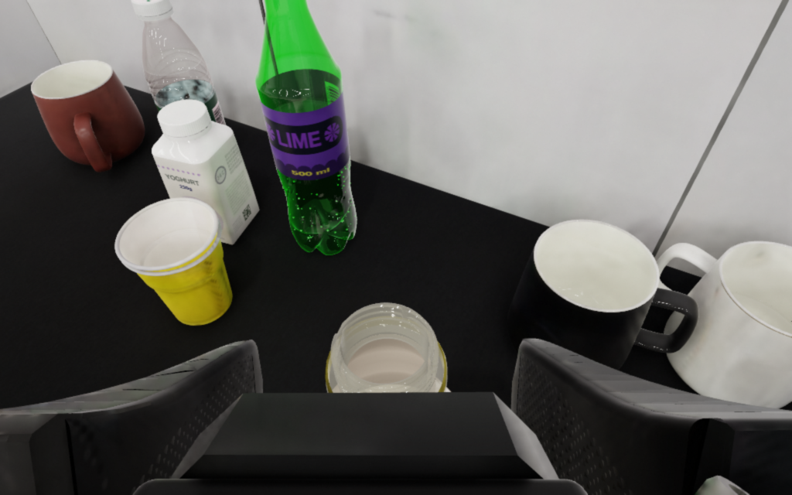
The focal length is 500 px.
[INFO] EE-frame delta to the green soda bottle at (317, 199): Left by 2.5 inches, up by 0.7 inches and forward by 11.7 inches.
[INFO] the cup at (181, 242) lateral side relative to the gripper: Left.
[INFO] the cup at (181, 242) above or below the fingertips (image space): Above.
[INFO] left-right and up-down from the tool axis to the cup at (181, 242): Left by 6.7 inches and down by 0.6 inches.
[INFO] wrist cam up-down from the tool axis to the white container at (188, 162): Up by 1.8 inches.
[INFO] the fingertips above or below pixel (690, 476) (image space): Above.
